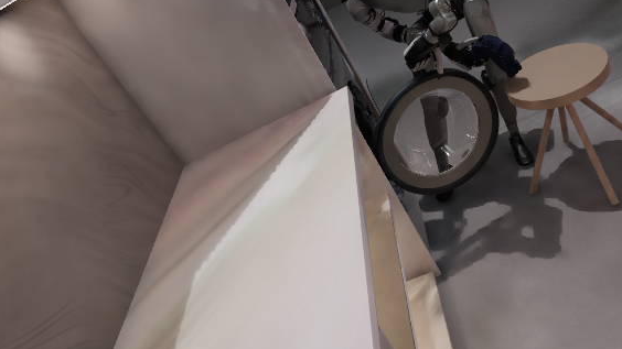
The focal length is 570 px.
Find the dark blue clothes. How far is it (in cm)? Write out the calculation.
Location: (490, 44)
Edge pixels: (472, 43), (520, 64)
Apparent span = sqrt((520 - 472)^2 + (64 - 43)^2) = 52 px
Real span: about 17.7 cm
Distance = focal length * real span / apparent span = 570 * 17.7 / 52 = 194.0 cm
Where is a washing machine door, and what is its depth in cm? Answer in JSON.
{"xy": [410, 130], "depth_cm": 193.1}
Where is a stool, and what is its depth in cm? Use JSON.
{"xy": [532, 89], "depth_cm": 194.2}
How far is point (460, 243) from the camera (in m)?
2.20
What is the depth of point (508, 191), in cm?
229.8
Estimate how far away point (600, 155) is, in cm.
220.3
